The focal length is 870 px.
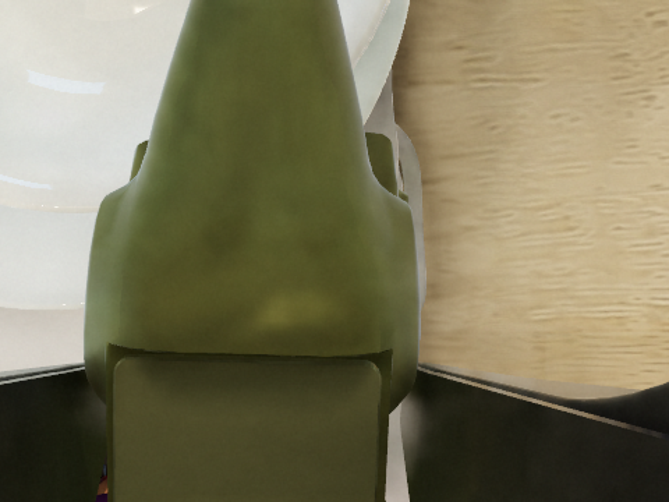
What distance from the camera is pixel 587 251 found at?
0.741 ft

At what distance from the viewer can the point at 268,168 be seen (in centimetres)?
9.7

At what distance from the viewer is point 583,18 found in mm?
219

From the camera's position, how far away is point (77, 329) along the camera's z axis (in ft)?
0.734

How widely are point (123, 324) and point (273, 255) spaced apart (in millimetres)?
18

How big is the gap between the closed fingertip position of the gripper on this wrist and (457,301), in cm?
11.6

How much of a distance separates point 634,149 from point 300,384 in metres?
0.155

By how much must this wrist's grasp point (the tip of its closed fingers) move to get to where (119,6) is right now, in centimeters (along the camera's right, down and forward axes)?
(-3.8, -7.6, 8.0)

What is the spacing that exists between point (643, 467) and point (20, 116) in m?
0.174

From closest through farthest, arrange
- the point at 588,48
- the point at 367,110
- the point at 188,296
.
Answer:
the point at 188,296 → the point at 367,110 → the point at 588,48

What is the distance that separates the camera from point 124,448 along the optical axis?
0.316 ft

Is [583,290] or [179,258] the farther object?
[583,290]

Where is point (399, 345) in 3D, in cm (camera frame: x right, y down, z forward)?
(0.7, 1.1, 10.0)

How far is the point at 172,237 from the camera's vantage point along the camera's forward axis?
93 millimetres

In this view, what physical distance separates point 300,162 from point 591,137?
0.470 ft

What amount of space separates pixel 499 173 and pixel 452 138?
0.59 inches

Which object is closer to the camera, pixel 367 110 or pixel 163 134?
pixel 163 134

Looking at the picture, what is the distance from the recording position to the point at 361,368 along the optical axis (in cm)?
9.7

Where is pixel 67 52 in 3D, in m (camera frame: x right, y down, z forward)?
(-0.063, -0.047, 0.202)

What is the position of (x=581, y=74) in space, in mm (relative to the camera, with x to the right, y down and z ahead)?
(62, -44, 221)

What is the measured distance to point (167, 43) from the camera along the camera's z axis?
20.2 cm

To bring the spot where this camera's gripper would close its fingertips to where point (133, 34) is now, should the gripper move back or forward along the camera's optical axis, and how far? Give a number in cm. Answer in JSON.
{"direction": "forward", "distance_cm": 8.2}

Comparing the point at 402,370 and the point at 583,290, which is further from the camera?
the point at 583,290

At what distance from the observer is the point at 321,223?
0.095 m

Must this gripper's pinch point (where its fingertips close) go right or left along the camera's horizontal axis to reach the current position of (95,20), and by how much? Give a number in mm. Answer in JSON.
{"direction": "left", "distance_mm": 44}

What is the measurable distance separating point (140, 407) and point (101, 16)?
132 millimetres

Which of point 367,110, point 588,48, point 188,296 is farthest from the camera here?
point 588,48
